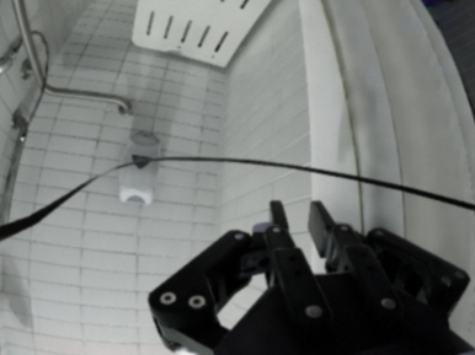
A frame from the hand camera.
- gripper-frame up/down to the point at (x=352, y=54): Up by 116 millimeters.
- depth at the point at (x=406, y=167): 220 millimeters.
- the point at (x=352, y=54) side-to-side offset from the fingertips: Right by 51 millimeters.
